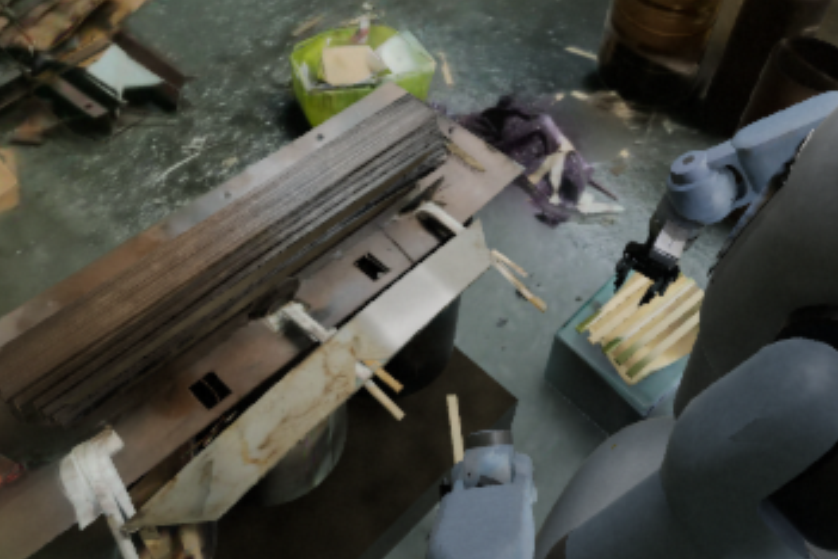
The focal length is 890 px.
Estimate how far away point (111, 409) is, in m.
1.015
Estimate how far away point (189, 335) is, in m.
1.011
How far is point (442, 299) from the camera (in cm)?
111.7
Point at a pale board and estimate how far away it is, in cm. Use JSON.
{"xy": [366, 345], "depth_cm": 105.7}
